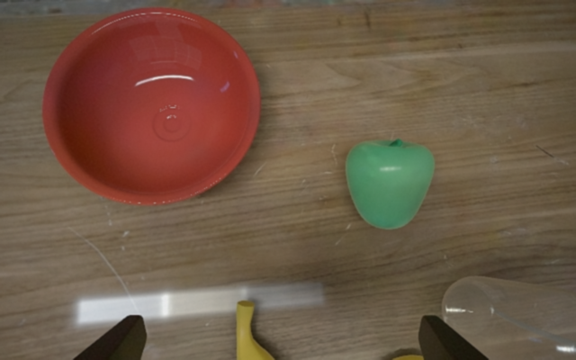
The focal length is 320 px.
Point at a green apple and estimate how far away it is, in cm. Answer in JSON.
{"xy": [392, 178], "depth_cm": 23.8}
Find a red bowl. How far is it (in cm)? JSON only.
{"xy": [159, 72], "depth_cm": 29.7}
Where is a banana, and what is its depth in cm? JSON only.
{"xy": [243, 333], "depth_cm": 25.8}
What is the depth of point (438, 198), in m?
0.310
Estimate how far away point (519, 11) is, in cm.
36.1
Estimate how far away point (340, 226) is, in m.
0.296
